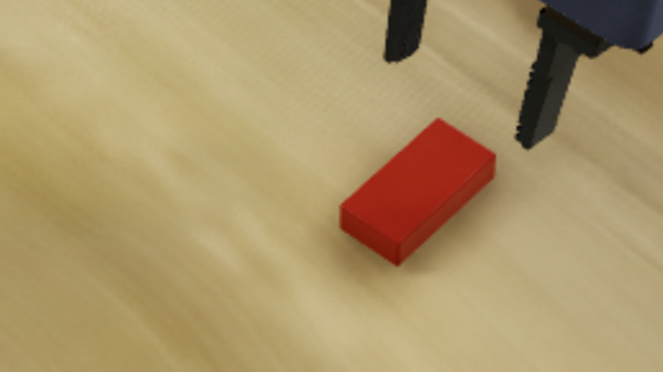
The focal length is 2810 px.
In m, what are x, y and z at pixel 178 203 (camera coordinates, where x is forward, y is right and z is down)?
(1.098, -0.060, 0.007)

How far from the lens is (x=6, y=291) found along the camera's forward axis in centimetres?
107.0

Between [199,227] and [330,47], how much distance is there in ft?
0.35

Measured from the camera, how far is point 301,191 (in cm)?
110.2

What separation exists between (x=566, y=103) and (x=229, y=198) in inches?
5.62

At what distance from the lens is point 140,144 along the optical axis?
1.12 meters

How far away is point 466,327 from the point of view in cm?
106.0

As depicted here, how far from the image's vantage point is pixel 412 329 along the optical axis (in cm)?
105.9

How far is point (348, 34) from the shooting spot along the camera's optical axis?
115.5cm

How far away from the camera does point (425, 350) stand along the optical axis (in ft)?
3.45

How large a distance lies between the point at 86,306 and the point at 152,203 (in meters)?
0.06

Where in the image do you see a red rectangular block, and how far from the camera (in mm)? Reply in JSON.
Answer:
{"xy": [404, 206], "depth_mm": 1077}

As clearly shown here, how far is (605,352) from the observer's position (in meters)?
1.05

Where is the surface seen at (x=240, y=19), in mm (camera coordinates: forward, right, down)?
(1161, -38, -69)
